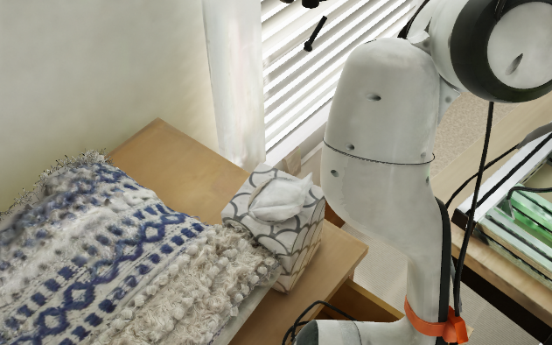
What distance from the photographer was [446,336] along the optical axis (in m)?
0.620

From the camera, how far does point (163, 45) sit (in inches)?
42.96

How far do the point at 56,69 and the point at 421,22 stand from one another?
2.023 feet

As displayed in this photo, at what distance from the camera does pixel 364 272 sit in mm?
1764

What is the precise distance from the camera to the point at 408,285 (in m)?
0.652

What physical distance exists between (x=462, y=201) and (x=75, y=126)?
68.5 centimetres

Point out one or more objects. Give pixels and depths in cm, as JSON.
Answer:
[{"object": "scale patterned tissue box", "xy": [298, 242], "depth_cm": 79.1}, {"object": "white tissue", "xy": [283, 194], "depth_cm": 78.8}]

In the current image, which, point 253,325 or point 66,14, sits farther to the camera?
point 66,14

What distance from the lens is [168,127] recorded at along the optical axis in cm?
110.2

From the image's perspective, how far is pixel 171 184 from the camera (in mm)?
1007

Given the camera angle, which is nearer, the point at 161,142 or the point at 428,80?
the point at 428,80

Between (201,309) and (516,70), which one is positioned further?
(201,309)

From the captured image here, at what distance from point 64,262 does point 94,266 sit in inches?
1.58

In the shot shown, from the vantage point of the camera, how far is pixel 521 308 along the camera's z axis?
0.905m

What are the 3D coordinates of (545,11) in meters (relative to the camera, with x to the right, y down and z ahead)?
(0.209, -0.125, 0.447)

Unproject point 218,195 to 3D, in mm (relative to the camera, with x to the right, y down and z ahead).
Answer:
(-99, 40, 990)

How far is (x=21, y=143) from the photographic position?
3.124 ft

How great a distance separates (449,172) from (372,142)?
52.6 centimetres
